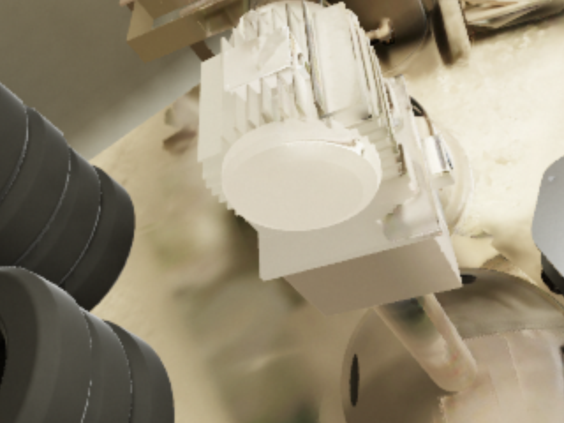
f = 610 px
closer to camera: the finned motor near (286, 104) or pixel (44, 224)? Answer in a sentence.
That would be the finned motor near (286, 104).
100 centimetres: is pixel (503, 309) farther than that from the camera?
Yes.
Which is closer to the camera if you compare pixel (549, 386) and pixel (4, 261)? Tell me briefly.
Pixel (549, 386), I think.
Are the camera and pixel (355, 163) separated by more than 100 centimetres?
No.
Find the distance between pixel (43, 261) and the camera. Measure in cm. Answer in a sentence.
That's 209 centimetres.
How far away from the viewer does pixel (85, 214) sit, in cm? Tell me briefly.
Depth: 221 centimetres.
